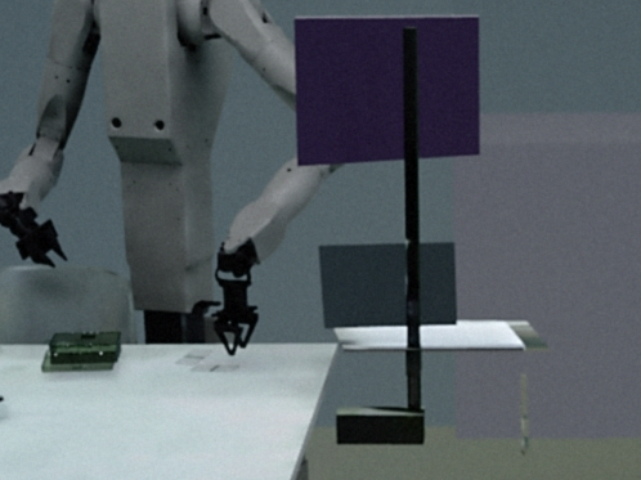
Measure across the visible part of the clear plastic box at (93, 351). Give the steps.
True size: about 18.2 cm
Opposite edges: (45, 353), (122, 351)
Size in pixels = sqrt((122 - 45)^2 + (353 - 351)^2) = 77 px
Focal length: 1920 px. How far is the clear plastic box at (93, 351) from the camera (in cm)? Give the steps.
Distance from the camera = focal length * true size / size in pixels = 1920 * 18.2 / 77 = 453.8 cm
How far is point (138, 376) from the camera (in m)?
4.456
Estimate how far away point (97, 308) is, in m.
4.801
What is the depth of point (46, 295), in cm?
482.6
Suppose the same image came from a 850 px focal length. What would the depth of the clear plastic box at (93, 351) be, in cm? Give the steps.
Distance from the camera = focal length * true size / size in pixels = 850 * 18.2 / 77 = 200.9 cm
